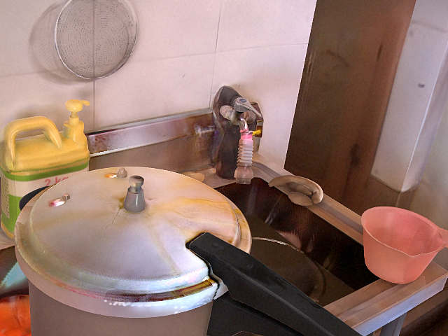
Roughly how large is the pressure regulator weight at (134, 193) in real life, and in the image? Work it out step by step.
Actual span ~ 4.7 cm
Edge pixels: (134, 175), (134, 212)
Span in pixels = 212 - 175 = 37 px
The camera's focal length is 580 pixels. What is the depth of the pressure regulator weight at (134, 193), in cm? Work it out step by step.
Distance from the camera = focal length * actual span / span in pixels = 580 * 4.7 / 37 = 73.7 cm
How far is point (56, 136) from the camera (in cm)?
100.8
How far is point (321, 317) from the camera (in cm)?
65.0
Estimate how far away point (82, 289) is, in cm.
65.2
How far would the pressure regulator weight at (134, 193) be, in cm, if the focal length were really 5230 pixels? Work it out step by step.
Distance from the camera = focal length * actual span / span in pixels = 5230 * 4.7 / 37 = 664.4 cm
